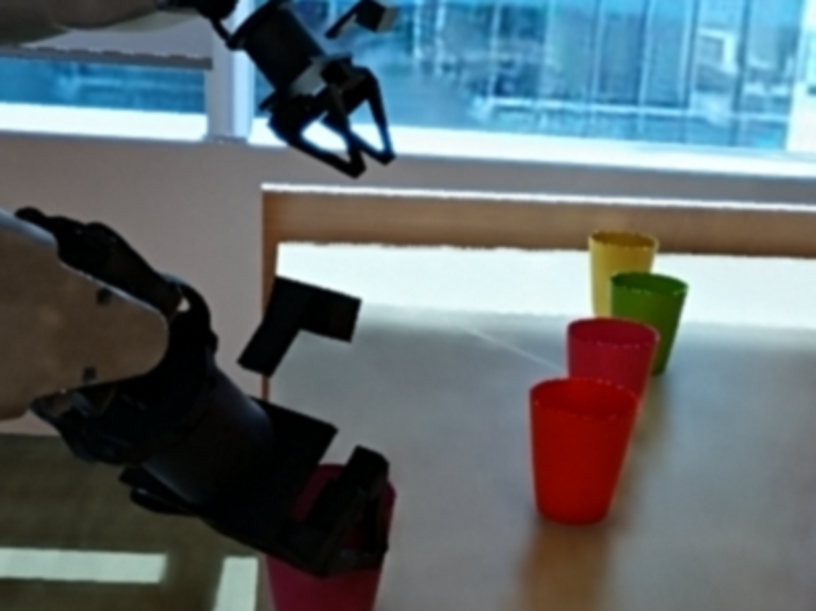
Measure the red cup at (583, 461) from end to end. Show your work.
Real span ~ 10.7 cm
Edges: (583, 378), (583, 525)
Apparent span = 525 - 378 = 147 px
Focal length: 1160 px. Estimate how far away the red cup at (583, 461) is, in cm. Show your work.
Depth = focal length * real span / apparent span = 1160 * 10.7 / 147 = 84.4 cm
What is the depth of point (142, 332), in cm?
44.7
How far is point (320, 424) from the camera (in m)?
0.555
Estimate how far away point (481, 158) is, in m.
2.494
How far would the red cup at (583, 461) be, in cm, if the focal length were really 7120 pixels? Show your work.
Depth = focal length * real span / apparent span = 7120 * 10.7 / 147 = 518.3 cm
